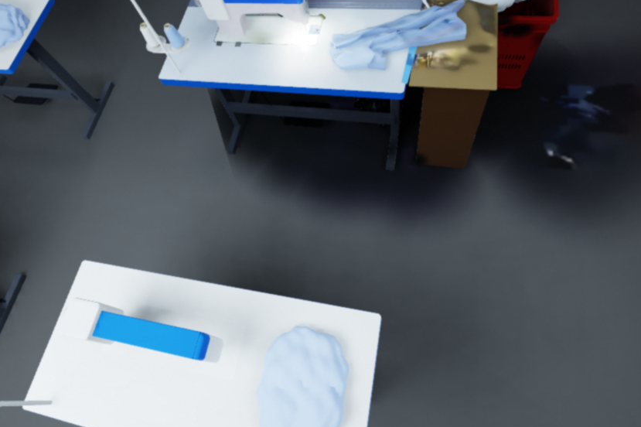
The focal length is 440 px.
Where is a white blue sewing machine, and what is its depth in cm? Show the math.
Position in the image: (298, 24)
Edges: (205, 11), (309, 11)
Size in pixels = 309 − 205 = 104 px
Actual size ≈ 45.8 cm
Distance from the camera = focal length × actual size / size in pixels = 440 × 45.8 / 104 = 193.8 cm
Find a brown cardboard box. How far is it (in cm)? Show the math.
Position in the image: (438, 67)
Edges: (403, 73), (492, 90)
Size in pixels = √((492 − 403)² + (90 − 73)²) = 91 px
Actual size ≈ 34.5 cm
Distance from the camera = focal length × actual size / size in pixels = 440 × 34.5 / 91 = 166.8 cm
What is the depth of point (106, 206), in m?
2.654
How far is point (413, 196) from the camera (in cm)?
233.3
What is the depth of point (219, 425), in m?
1.334
